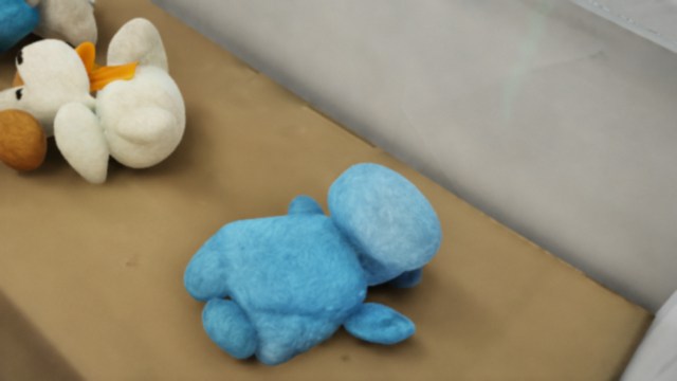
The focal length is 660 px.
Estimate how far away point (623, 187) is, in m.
0.192
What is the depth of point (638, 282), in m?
0.207
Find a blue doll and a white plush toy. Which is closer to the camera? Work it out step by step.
Blue doll: at (312, 253), depth ≈ 17.1 cm
White plush toy: at (59, 83), depth ≈ 20.0 cm
Comparison: 17.1 < 20.0
Closer: blue doll
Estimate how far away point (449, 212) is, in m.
0.229
